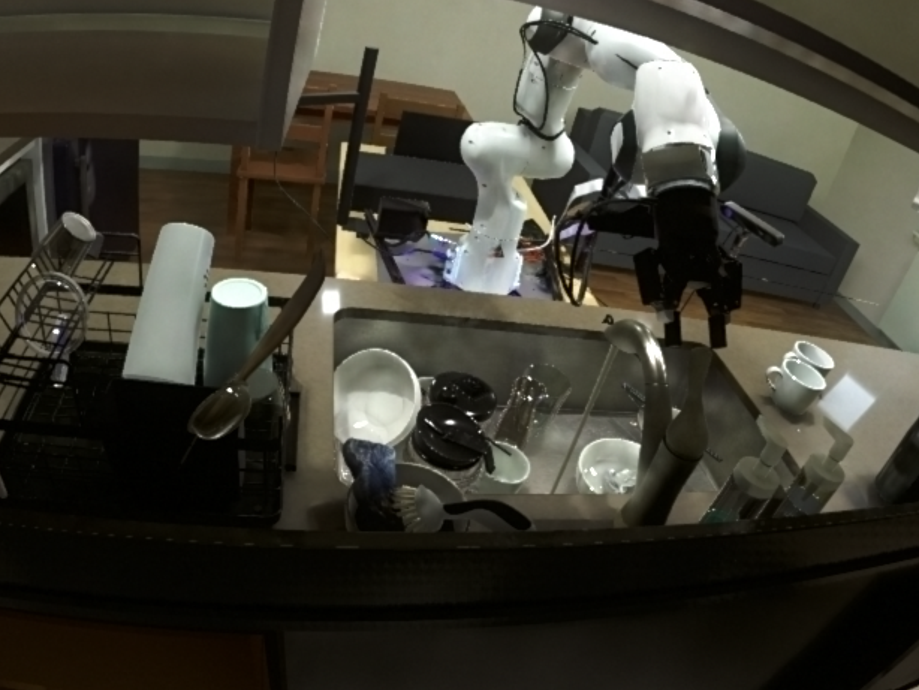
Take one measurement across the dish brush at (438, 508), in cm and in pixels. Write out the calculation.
Real size ≈ 12.4 cm
Opposite edges: (394, 508), (514, 508)
Apparent size = 514 - 394 = 120 px
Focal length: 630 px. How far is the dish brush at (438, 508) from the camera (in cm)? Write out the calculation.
Depth = focal length · real size / apparent size = 630 · 12.4 / 120 = 65.1 cm
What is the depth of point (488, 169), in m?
1.25
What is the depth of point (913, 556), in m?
0.85
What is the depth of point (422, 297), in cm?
107.2
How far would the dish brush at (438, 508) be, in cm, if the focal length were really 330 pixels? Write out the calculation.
Depth = focal length · real size / apparent size = 330 · 12.4 / 120 = 34.1 cm
